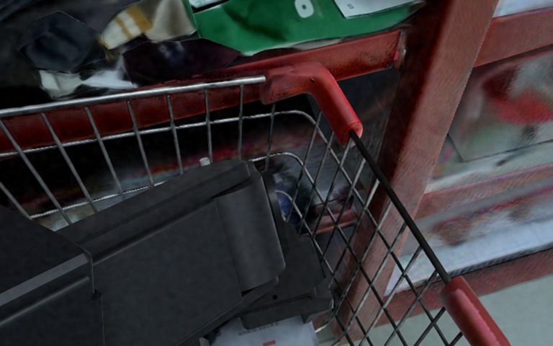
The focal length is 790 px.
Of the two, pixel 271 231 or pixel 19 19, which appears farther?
pixel 19 19

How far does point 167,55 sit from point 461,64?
0.288m

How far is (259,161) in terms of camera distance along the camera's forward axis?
967 millimetres

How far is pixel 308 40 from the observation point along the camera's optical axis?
0.650 m

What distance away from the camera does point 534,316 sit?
1.378 metres

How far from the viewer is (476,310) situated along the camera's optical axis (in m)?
0.544

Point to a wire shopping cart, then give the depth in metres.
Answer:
(344,114), 0.637 metres

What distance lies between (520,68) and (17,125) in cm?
52.3

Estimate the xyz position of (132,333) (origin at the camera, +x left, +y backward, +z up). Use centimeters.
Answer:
(6.9, -37.9, -7.7)

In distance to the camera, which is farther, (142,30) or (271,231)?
(142,30)

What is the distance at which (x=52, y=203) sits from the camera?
0.915 m

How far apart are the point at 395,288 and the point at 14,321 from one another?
1.312 feet

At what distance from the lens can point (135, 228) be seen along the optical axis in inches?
15.49

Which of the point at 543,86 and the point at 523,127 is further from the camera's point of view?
the point at 523,127

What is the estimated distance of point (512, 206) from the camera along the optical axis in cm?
123.0

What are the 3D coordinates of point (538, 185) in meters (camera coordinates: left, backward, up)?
(-0.399, -1.197, -0.019)

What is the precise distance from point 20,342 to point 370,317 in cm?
100.1

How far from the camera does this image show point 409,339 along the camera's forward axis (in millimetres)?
1342
